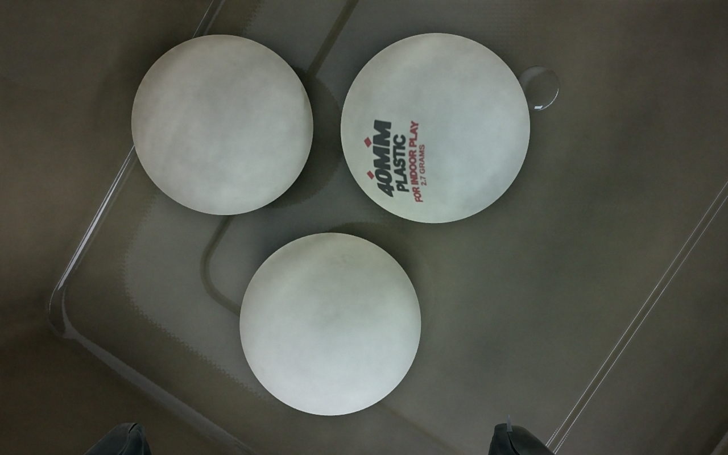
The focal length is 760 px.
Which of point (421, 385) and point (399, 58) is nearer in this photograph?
point (399, 58)

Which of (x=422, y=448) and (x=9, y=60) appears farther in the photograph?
(x=422, y=448)

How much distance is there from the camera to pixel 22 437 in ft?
0.556

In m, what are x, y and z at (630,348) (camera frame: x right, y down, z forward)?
(0.064, 0.029, 0.181)

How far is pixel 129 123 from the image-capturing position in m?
0.193

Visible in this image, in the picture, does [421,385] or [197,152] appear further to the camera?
[421,385]

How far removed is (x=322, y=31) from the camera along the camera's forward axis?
0.617 ft

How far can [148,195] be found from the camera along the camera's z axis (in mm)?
198

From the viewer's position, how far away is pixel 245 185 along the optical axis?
159 mm

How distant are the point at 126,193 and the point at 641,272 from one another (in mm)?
131

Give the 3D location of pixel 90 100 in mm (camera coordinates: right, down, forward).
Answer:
(-64, -30, 177)

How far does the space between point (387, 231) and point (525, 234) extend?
33 mm

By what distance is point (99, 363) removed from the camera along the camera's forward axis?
0.662 ft

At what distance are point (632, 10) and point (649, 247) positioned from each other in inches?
2.17

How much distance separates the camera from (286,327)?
0.151 m

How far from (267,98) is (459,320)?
0.072m

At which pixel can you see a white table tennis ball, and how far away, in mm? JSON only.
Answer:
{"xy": [339, 287], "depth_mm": 152}

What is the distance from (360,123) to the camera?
0.150 metres
